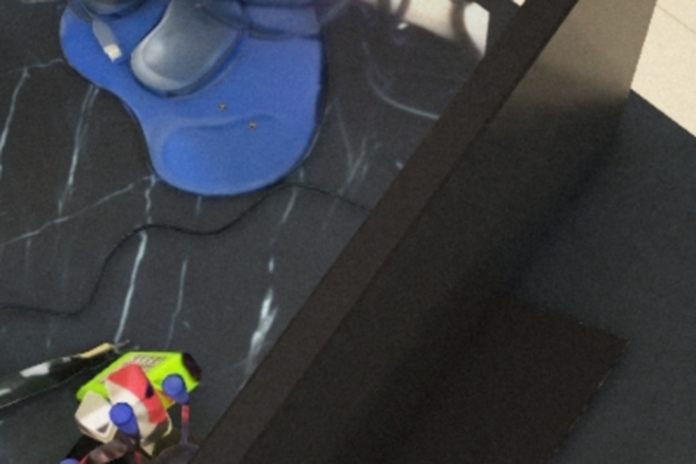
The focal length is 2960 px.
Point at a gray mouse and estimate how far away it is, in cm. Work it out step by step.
Location: (174, 60)
Edges: (159, 19), (218, 66)
Apparent span = sqrt((218 - 159)^2 + (66 - 19)^2) = 75 px
True span ≈ 6.4 cm
Distance = focal length * true span / apparent span = 2960 * 6.4 / 75 = 252.6 cm
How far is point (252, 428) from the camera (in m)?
1.844
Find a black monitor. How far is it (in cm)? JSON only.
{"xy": [446, 424], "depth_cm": 233.0}
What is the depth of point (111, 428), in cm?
220.5
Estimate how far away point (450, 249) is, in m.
2.069
